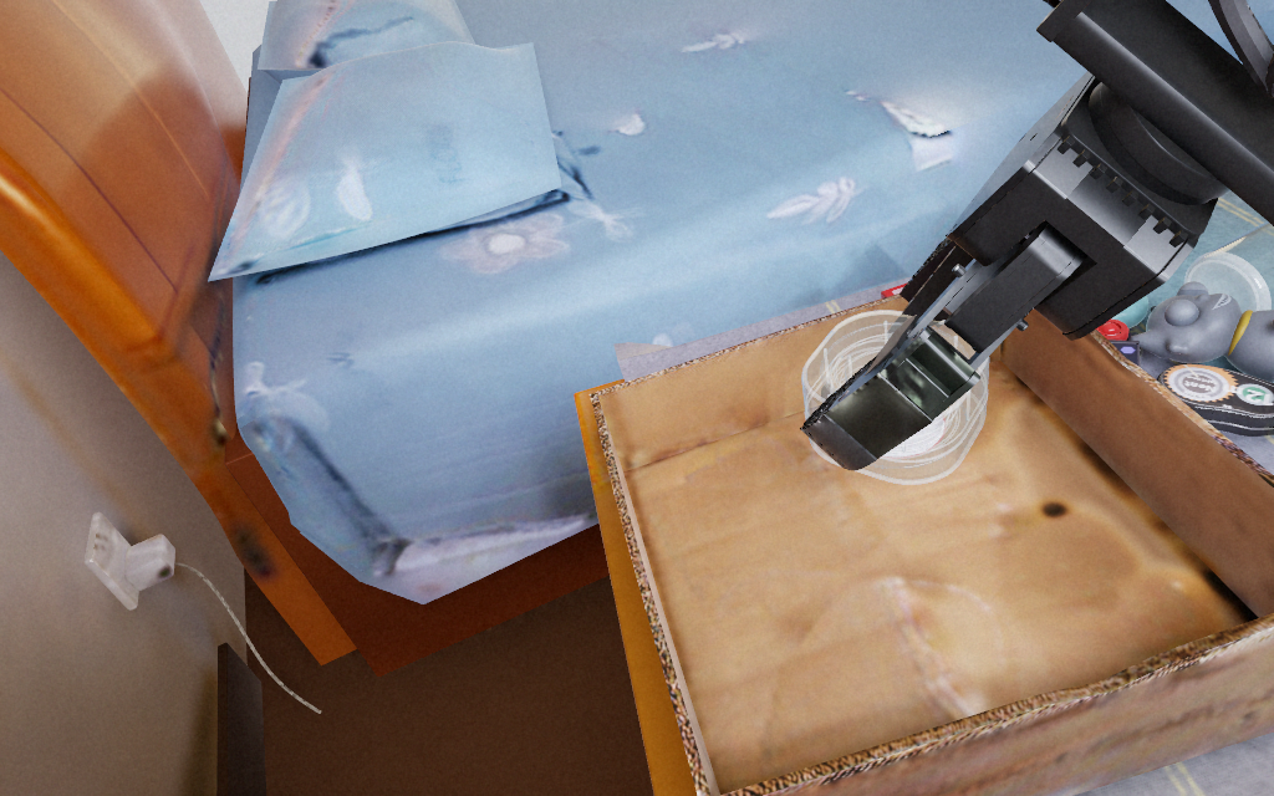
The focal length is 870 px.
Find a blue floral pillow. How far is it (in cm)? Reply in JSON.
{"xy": [306, 189], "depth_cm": 113.5}
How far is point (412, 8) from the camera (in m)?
1.692
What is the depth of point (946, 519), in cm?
43.5
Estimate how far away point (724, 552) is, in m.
0.454
